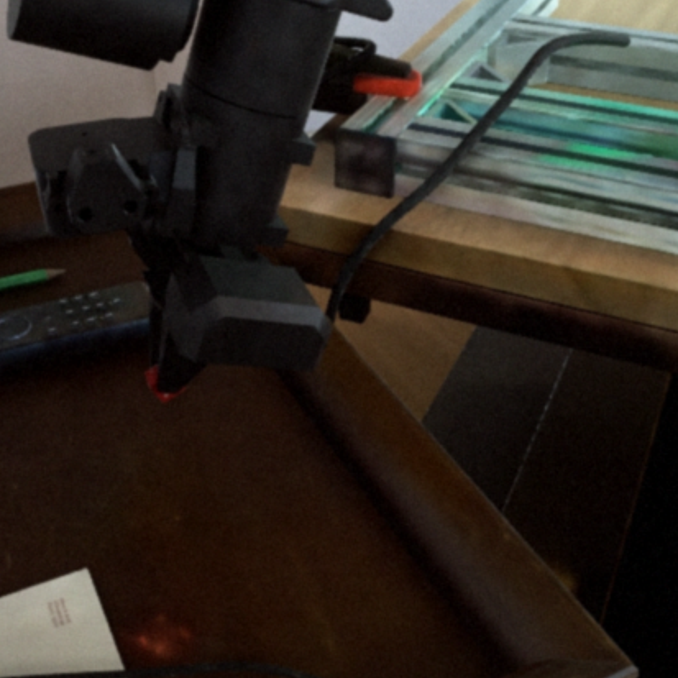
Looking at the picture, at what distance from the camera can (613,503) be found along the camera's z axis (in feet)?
3.489

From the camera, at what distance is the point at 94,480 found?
468mm

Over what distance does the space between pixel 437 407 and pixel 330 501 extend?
885mm

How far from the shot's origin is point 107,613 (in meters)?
0.403

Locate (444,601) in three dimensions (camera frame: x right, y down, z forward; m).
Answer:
(0.046, 0.114, 0.413)

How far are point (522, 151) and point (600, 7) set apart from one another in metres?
0.421

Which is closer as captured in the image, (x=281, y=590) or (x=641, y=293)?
(x=281, y=590)

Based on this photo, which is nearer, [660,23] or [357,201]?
[357,201]

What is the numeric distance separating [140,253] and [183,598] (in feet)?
0.532

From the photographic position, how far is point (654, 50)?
679 mm

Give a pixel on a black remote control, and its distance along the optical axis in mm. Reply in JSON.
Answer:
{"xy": [102, 314], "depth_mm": 554}

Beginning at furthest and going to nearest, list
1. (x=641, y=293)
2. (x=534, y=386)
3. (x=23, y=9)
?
(x=534, y=386), (x=641, y=293), (x=23, y=9)

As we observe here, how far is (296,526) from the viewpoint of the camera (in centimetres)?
44.6

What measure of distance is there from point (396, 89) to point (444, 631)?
0.343 metres

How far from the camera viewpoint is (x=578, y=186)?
1.706ft

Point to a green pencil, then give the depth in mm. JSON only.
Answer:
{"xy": [22, 281], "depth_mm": 606}

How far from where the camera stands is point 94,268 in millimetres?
629

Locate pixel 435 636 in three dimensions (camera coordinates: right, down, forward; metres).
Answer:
(0.040, 0.124, 0.398)

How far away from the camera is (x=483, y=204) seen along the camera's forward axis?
550mm
